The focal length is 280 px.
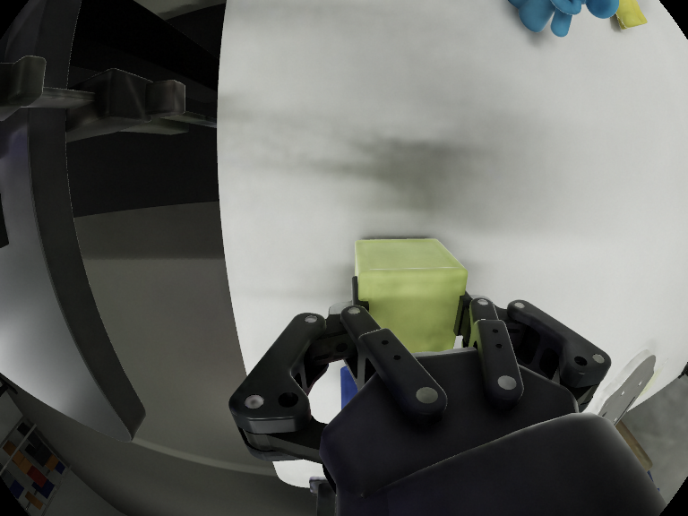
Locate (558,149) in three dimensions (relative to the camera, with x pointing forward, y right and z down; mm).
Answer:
(166, 170, -86)

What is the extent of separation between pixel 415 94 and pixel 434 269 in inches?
4.50

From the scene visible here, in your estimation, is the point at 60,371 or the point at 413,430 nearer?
the point at 413,430

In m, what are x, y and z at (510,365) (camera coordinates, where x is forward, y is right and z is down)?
(0.073, 0.052, 0.034)

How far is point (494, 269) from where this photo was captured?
0.655 ft

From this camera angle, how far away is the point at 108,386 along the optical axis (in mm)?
112

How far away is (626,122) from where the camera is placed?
0.150 metres

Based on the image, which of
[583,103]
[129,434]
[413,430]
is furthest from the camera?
[583,103]

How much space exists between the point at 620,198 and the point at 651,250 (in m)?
0.122

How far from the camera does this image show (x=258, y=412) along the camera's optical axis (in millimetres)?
67

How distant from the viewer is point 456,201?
0.595 ft

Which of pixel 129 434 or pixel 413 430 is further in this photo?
pixel 129 434

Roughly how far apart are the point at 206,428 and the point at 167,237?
103.5 centimetres

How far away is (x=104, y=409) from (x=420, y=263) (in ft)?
0.696

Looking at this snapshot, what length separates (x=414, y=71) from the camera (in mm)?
151

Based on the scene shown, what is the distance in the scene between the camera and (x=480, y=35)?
138mm

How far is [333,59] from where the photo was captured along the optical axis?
148mm
